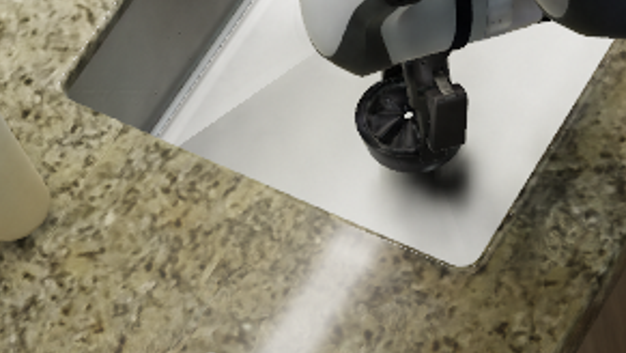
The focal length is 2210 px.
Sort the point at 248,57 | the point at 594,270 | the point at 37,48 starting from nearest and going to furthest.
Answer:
the point at 594,270
the point at 37,48
the point at 248,57

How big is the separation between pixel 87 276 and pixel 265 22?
0.381 m

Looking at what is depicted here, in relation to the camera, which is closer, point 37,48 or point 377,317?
point 377,317

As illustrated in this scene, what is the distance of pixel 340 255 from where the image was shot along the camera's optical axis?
5.417 ft

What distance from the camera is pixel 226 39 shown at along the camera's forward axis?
6.478 feet

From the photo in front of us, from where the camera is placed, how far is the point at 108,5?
1824 mm

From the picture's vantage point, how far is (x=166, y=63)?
192.0 cm

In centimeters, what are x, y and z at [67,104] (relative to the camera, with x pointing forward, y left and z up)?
(178.0, 19.8, 5.8)

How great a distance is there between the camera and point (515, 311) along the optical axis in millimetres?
1595

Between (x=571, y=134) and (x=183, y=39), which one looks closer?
(x=571, y=134)

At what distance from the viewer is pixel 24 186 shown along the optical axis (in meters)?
1.683

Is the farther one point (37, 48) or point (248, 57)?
point (248, 57)

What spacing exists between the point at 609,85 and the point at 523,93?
0.690 ft

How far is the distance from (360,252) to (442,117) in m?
0.137

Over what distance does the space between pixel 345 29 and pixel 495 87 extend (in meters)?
0.416

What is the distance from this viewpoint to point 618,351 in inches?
70.40

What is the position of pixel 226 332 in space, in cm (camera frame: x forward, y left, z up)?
(163.9, 6.4, -11.6)

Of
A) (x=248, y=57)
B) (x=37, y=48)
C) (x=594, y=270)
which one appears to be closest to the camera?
(x=594, y=270)

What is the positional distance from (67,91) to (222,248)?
22.0cm

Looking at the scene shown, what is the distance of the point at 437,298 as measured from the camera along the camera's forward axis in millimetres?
1614

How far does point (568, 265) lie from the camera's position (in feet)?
5.262

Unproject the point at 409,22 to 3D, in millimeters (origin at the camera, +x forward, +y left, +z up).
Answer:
(1504, -66, 104)

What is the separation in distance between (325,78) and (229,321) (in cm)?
36.0
